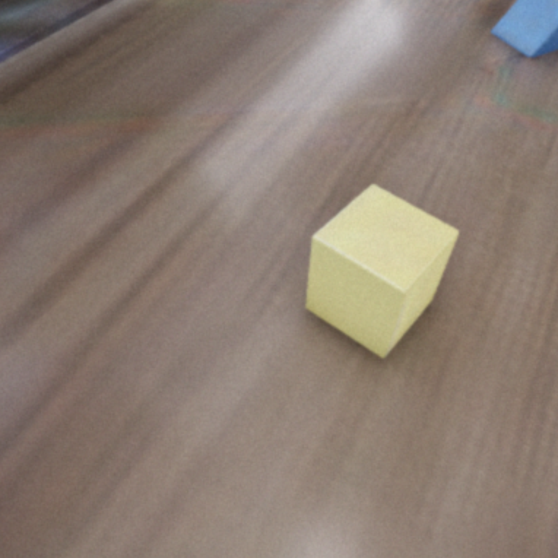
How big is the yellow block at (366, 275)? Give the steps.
Physical size ≈ 4.1 cm
Opposite edges: (334, 326), (412, 206)
Size in pixels = √((412 − 334)² + (326 − 206)²) = 143 px
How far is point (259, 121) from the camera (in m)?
0.214
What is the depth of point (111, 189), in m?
0.182
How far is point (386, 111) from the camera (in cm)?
22.8
